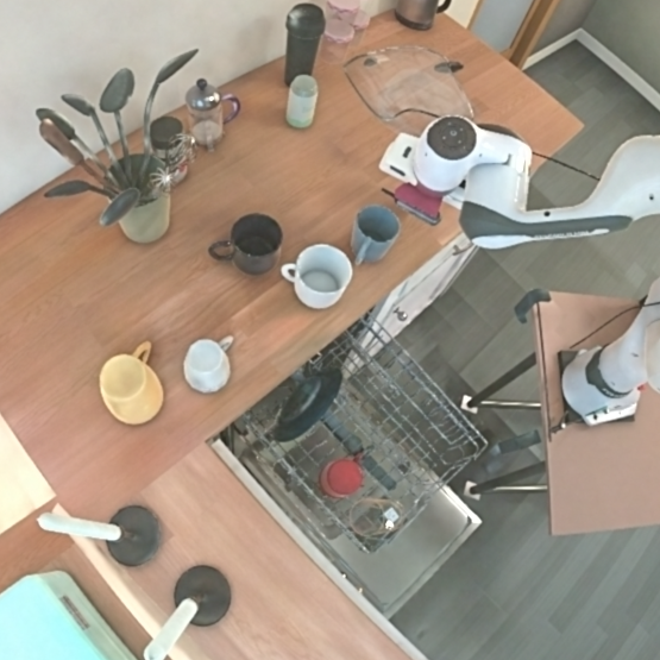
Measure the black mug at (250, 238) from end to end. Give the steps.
True size ~ 11.5 cm
Edge pixels: (236, 268), (262, 214)
Apparent size = sqrt((262 - 236)**2 + (268 - 214)**2) = 60 px
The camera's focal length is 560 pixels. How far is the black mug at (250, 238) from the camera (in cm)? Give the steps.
Depth = focal length * true size / apparent size = 560 * 11.5 / 60 = 107.3 cm
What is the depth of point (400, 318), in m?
1.404
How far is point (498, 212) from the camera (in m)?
0.762
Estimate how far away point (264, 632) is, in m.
0.802
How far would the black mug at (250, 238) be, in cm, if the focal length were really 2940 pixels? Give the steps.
Depth = focal length * true size / apparent size = 2940 * 11.5 / 60 = 563.5 cm
